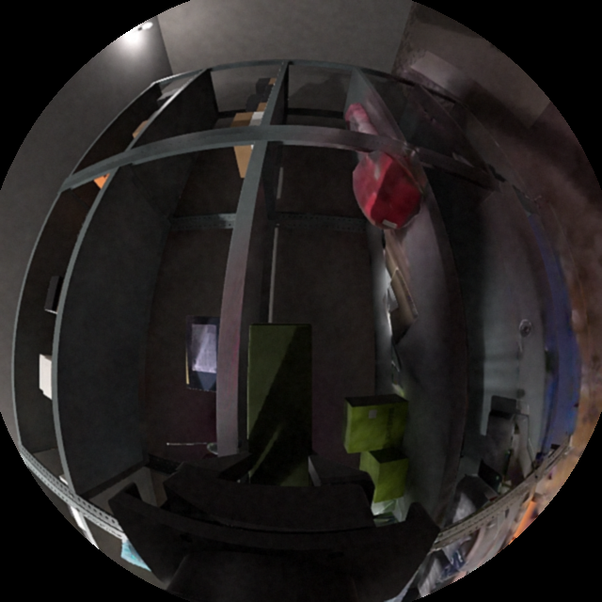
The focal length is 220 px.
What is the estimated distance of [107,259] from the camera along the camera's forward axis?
1.533 feet

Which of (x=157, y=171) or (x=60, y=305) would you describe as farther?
(x=157, y=171)

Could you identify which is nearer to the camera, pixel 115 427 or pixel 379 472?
pixel 379 472

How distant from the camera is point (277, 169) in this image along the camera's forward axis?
87.5cm

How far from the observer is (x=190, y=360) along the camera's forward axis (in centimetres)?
31.3

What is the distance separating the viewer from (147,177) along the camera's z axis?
58.2cm

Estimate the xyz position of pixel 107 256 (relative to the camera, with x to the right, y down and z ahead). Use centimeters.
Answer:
(-57.0, -13.2, 46.6)

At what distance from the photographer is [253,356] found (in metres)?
0.118

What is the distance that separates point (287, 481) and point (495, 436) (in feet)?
2.411

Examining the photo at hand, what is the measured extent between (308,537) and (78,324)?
0.659m

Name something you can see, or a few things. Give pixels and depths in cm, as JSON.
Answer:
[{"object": "green box", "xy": [375, 416], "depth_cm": 42.1}]

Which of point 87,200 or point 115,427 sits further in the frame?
point 87,200

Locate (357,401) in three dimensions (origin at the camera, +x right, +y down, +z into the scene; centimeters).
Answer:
(13.0, 23.0, 46.0)

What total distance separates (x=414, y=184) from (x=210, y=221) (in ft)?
2.389

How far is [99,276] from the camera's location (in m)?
0.437

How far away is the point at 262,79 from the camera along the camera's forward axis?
0.738 m

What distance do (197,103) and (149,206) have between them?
699 mm

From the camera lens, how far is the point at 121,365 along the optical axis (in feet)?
1.744
